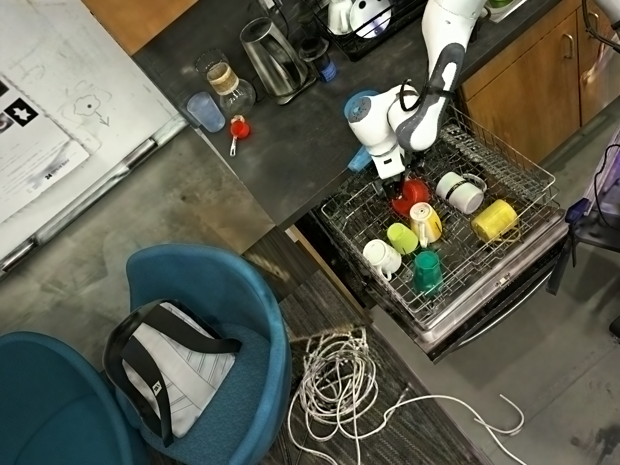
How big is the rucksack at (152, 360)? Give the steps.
Actual size ≈ 41.9 cm
Endpoints: (110, 332), (210, 399)
Apparent size = √((210 - 110)² + (399 - 332)²) = 120 px
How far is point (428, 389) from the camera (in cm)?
207.4
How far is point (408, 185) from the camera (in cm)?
167.1
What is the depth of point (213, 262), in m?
1.760
